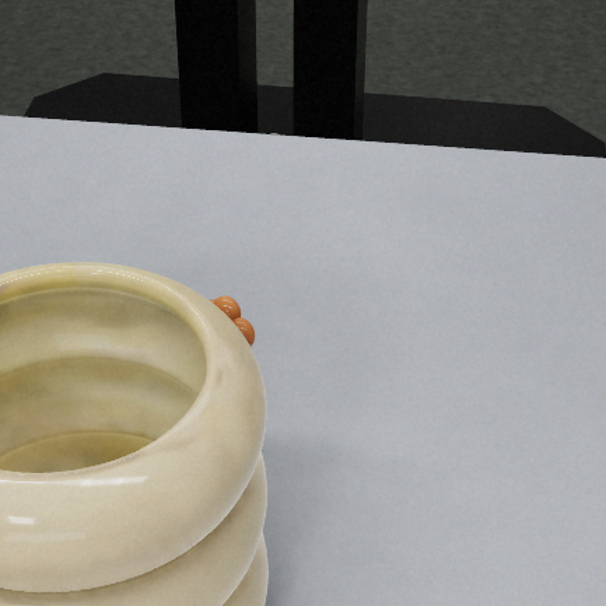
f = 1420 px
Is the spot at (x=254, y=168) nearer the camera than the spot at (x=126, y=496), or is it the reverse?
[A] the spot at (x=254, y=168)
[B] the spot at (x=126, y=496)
[B]
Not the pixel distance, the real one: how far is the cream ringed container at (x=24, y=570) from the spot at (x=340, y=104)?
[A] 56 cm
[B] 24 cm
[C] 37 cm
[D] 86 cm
[D]
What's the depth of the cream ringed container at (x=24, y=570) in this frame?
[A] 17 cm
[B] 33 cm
[B]
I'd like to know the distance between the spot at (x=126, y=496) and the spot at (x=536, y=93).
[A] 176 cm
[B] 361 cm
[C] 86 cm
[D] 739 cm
[A]
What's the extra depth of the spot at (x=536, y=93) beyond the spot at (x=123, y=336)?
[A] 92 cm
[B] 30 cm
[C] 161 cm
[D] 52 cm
[C]
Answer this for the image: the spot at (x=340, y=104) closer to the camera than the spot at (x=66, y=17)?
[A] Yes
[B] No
[A]
